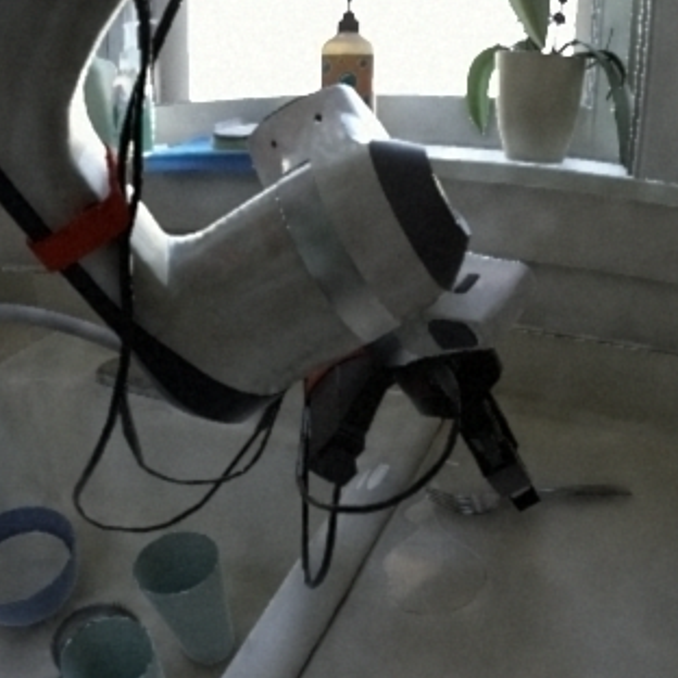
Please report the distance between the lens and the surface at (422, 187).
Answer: 268mm
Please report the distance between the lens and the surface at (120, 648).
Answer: 486mm
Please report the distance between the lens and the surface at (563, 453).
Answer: 558mm
